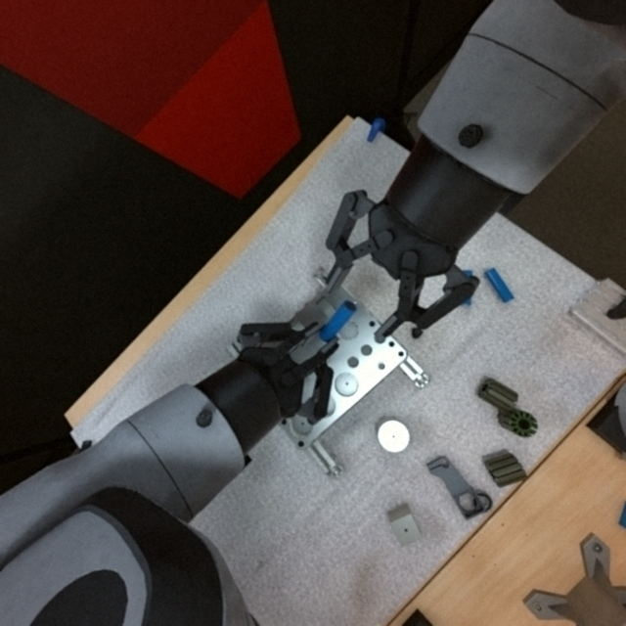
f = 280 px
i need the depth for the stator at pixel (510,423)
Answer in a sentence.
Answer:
Its depth is about 42.7 cm.
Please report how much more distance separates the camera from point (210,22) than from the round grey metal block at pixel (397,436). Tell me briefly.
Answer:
About 11.9 cm.
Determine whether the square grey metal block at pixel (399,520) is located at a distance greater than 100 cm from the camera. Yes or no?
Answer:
No.
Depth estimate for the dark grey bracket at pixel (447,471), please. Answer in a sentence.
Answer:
That's 45.5 cm.
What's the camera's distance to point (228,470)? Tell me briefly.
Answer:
About 20.2 cm.
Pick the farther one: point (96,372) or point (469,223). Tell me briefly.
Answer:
Farther: point (96,372)
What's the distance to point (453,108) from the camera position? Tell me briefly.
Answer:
15.4 cm from the camera.
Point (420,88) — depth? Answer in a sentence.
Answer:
It's roughly 136.4 cm from the lens.
